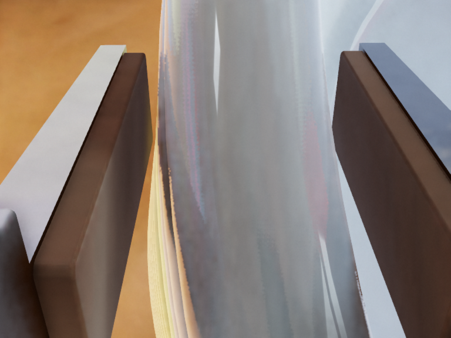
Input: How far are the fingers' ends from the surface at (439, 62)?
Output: 14.4 cm
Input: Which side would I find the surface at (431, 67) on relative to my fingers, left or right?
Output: Right
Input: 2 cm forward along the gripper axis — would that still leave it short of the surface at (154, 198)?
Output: Yes
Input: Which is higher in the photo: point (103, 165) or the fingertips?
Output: The fingertips
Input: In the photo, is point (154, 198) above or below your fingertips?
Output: Below
